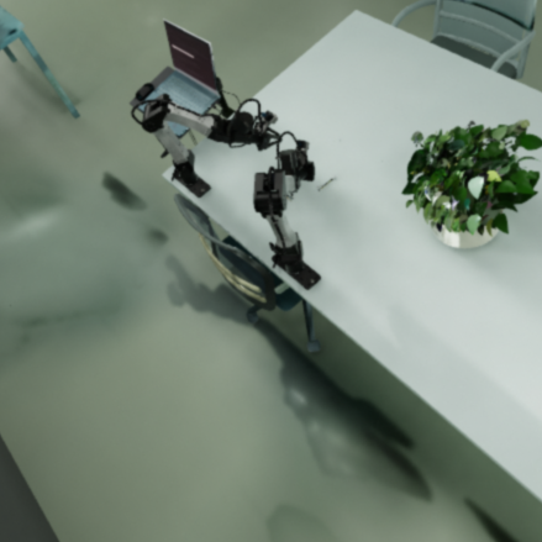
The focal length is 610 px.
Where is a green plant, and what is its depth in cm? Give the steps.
Position in the image: (469, 196)
Edges: (406, 186), (536, 182)
Apparent size = √((536 − 406)² + (186 − 182)²) = 130 px
Actual size ≈ 38.9 cm
Distance from the camera = focal length × actual size / apparent size = 610 × 38.9 / 130 = 182.5 cm
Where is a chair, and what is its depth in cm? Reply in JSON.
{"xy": [256, 275], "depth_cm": 238.4}
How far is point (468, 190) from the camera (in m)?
1.887
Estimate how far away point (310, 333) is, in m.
2.756
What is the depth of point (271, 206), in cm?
180.4
